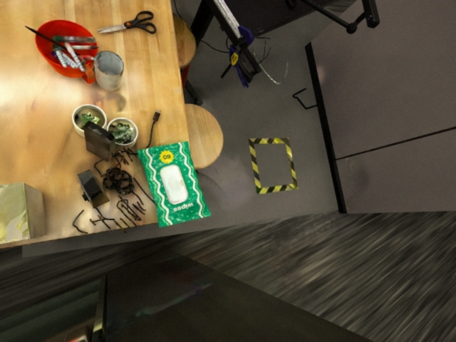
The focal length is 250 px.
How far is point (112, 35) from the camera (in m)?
0.78
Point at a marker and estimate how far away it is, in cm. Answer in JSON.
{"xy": [82, 40], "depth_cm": 66.6}
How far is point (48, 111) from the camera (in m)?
0.67
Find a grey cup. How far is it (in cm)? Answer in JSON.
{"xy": [109, 68], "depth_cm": 74.6}
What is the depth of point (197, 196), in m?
0.75
